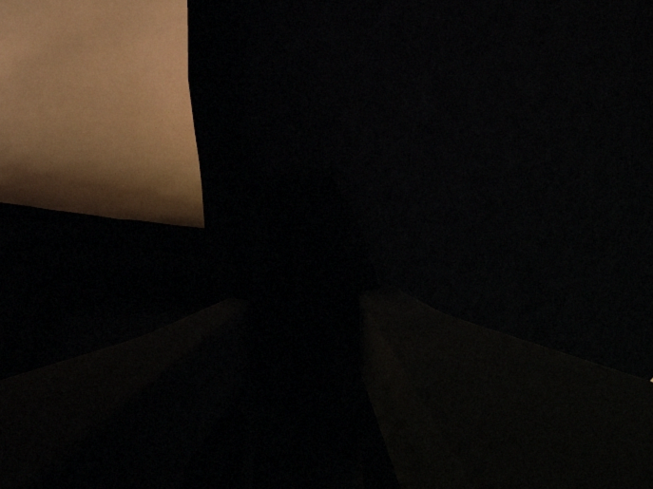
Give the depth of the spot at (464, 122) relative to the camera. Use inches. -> 4.3 inches
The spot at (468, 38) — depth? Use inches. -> 4.1 inches
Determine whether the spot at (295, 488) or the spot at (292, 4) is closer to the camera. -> the spot at (292, 4)
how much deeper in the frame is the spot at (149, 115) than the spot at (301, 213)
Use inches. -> 7.9 inches
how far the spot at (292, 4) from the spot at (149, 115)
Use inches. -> 8.5 inches
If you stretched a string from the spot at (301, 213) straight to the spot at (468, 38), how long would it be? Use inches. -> 1.5 inches
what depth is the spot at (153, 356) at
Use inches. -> 2.4 inches
